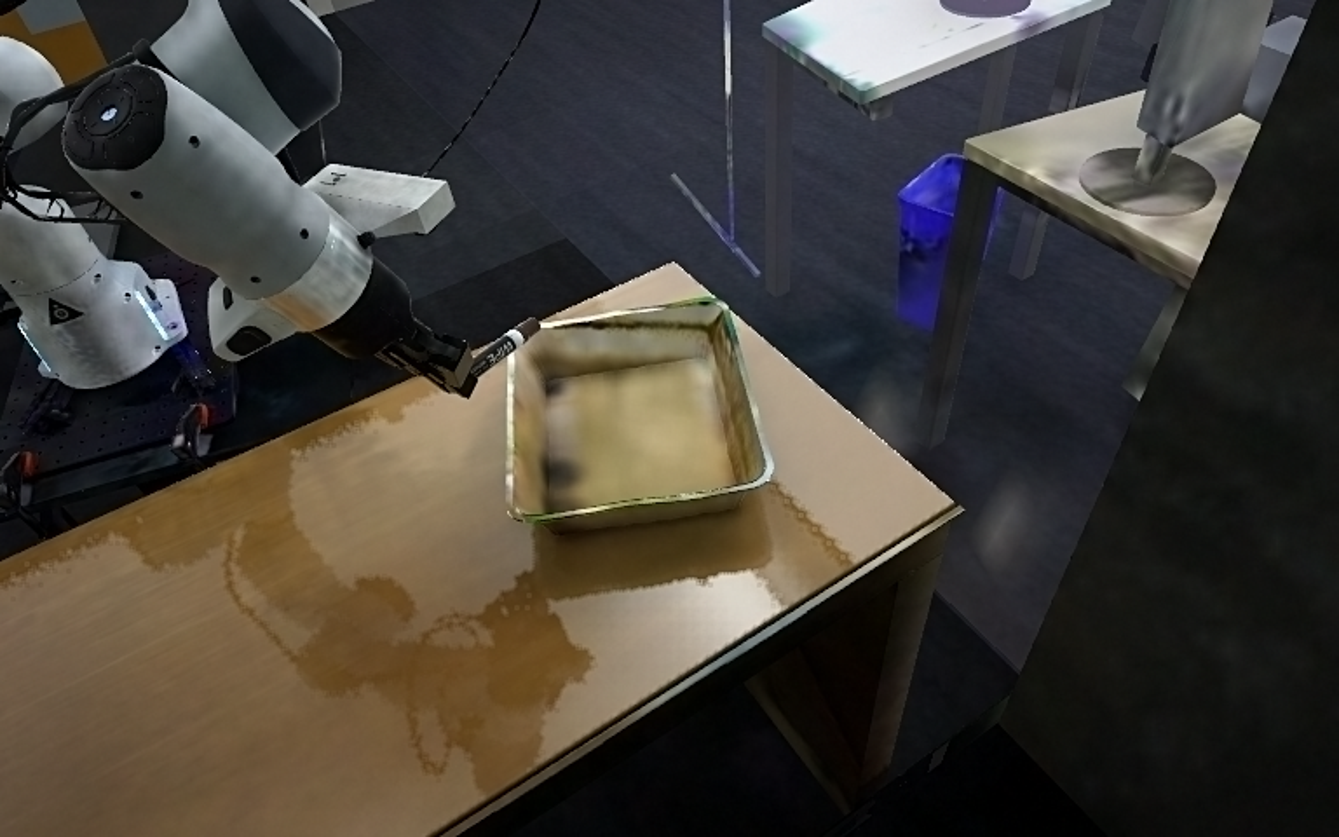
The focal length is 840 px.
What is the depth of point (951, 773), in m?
1.43
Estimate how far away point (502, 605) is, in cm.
79.6
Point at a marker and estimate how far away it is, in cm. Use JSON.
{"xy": [515, 342], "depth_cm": 81.2}
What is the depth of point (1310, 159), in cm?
66.6
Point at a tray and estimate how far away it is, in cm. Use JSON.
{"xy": [628, 407], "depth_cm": 96.6}
